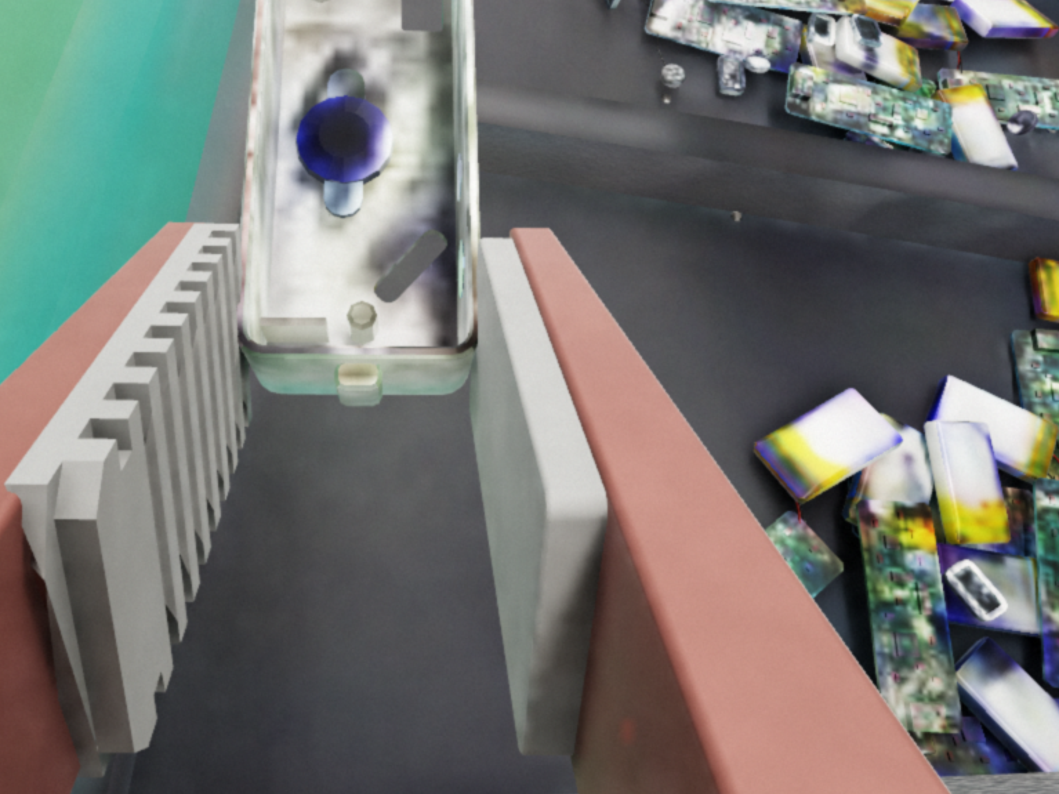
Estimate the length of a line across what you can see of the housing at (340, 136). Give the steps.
Physical size ≈ 2.3 cm
Opposite edges: (247, 134), (477, 140)
Size in the image = √((477 - 247)² + (140 - 134)²) = 230 px
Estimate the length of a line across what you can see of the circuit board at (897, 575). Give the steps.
Physical size ≈ 1.9 cm
Opposite edges: (864, 579), (940, 570)
Size in the image = √((940 - 864)² + (579 - 570)²) = 77 px
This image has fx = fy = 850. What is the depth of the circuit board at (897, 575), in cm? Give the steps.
Depth = focal length × physical size / size in the image = 850 × 1.9 / 77 = 21.0 cm
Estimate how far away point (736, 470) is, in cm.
22.1
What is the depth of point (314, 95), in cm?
10.0
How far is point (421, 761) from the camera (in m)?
0.187
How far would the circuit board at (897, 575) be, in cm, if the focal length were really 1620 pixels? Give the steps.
Depth = focal length × physical size / size in the image = 1620 × 1.9 / 77 = 40.0 cm
